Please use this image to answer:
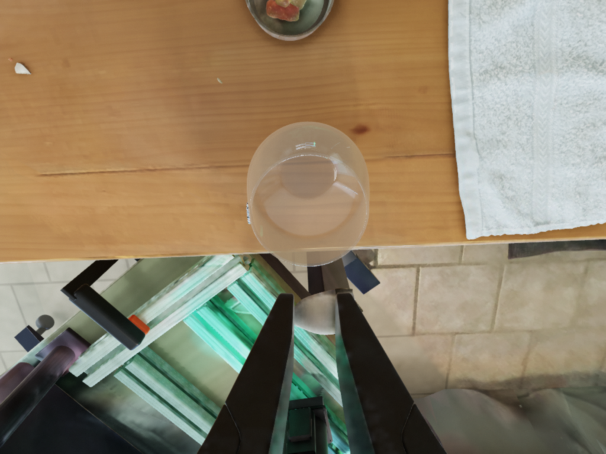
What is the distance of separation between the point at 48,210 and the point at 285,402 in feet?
1.077

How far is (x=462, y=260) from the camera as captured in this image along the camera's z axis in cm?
131.3

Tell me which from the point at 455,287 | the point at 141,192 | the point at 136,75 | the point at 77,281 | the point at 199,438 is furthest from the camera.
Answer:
the point at 455,287

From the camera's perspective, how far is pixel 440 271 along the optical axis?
1328 millimetres

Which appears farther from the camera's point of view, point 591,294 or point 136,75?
point 591,294

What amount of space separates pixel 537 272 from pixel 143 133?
146.0 centimetres

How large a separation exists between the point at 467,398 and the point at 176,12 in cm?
165.7

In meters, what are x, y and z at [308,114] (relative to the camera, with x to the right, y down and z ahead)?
(0.005, -0.092, 0.290)

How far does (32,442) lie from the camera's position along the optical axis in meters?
0.447

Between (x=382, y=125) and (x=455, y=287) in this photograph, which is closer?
(x=382, y=125)

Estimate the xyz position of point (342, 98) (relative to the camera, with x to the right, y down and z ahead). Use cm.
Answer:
(3.2, -10.3, 28.6)

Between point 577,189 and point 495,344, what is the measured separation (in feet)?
4.461

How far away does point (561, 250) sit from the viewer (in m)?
1.289

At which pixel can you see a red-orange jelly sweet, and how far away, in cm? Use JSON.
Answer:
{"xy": [271, 7], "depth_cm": 25.4}

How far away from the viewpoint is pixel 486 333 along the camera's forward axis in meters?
1.425

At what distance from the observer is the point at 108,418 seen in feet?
1.771

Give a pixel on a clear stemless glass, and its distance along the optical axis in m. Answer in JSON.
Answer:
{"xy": [329, 219], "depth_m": 0.296}

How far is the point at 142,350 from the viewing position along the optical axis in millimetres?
479

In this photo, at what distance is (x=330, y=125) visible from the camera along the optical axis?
0.293 m
